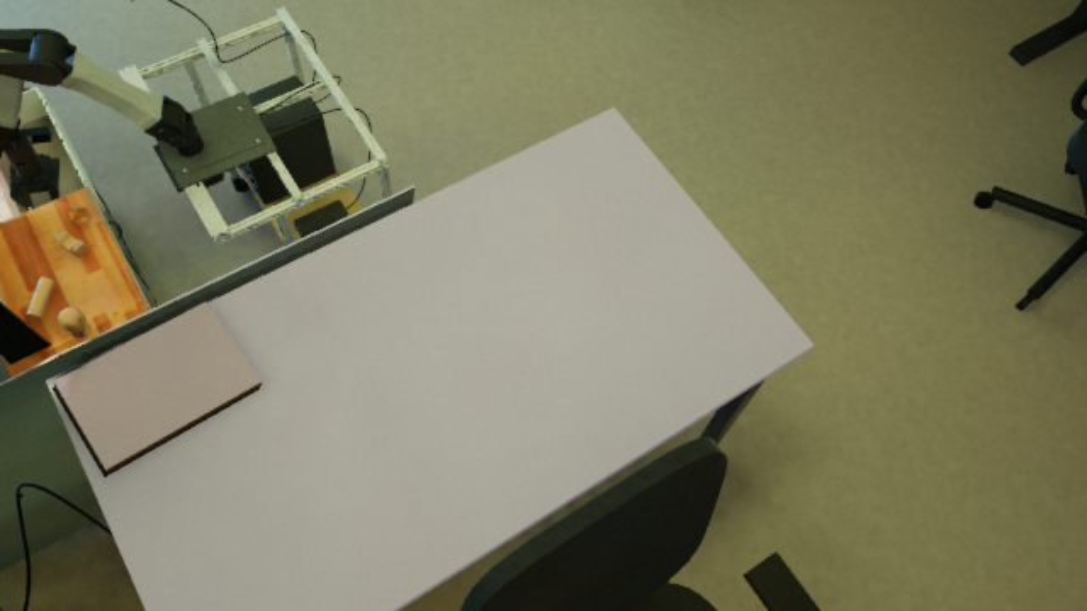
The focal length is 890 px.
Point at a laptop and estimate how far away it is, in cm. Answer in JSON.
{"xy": [187, 387], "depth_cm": 164.5}
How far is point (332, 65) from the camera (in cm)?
294.6
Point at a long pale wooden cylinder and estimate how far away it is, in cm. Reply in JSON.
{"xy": [48, 284], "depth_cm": 189.5}
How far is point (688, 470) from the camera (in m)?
1.248
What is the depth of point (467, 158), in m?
2.805
